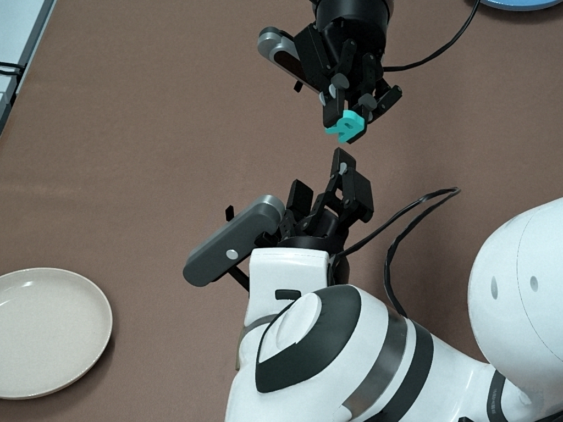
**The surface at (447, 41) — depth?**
approximately 1.99 m

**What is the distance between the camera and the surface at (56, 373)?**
approximately 1.59 m

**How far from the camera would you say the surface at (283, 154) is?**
approximately 1.84 m

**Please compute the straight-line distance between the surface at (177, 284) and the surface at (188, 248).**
approximately 0.06 m

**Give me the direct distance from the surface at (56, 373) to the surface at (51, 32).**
approximately 0.66 m

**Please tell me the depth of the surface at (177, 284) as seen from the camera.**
approximately 1.69 m

